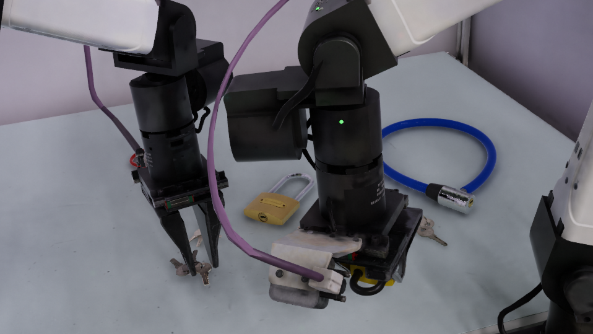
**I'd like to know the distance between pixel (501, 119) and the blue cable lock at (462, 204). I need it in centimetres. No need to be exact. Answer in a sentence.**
The distance of pixel (501, 119) from the blue cable lock at (462, 204) is about 28 cm.

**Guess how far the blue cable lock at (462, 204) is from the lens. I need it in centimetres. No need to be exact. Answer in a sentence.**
The distance from the camera to the blue cable lock at (462, 204) is 87 cm.

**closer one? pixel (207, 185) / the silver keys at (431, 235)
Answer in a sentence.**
In the comparison between pixel (207, 185) and the silver keys at (431, 235), the closer to the camera is pixel (207, 185).

